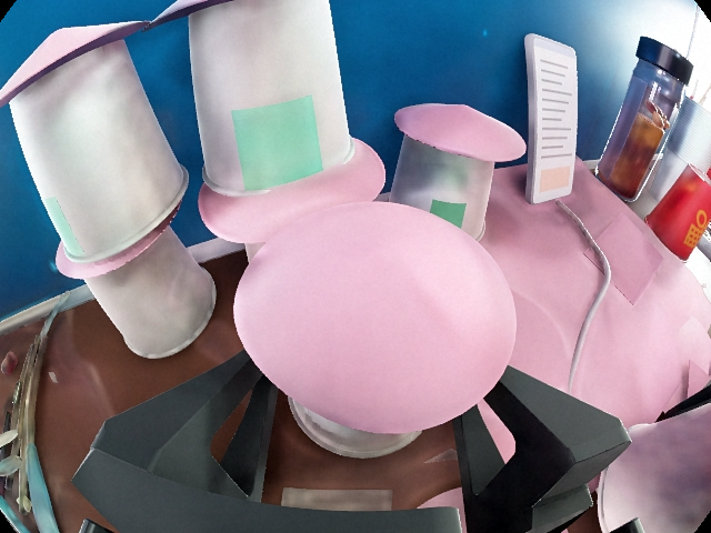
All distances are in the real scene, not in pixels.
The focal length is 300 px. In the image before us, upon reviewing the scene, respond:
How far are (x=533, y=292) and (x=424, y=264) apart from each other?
0.423 feet

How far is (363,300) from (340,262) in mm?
11

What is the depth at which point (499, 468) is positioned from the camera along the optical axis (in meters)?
0.076

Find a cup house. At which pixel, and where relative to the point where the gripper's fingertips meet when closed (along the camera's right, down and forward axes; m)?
(387, 329), offset (0.004, -0.018, -0.054)

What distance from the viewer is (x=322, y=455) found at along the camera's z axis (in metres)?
0.109

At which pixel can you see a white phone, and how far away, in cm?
(546, 103), 17.5 cm

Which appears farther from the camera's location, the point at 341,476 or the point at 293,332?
the point at 341,476

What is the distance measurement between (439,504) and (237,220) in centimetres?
13.7

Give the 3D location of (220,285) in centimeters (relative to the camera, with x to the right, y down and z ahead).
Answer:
(-8.3, 1.2, 16.9)

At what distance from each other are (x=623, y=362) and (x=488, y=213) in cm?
14.4

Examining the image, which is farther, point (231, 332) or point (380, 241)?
point (231, 332)

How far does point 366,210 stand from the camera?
0.305 ft

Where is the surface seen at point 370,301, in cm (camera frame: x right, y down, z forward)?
(0.3, 0.7, 6.2)

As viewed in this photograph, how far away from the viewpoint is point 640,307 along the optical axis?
0.145 m

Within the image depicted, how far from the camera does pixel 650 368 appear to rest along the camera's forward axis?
0.375 ft

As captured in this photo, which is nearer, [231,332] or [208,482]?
[208,482]

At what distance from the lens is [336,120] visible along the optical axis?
4.01 inches

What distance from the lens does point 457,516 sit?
3.2 cm

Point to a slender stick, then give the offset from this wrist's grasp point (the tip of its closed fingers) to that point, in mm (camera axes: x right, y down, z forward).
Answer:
(38, 339), offset (-238, 24, 10)

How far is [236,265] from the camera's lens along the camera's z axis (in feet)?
0.590
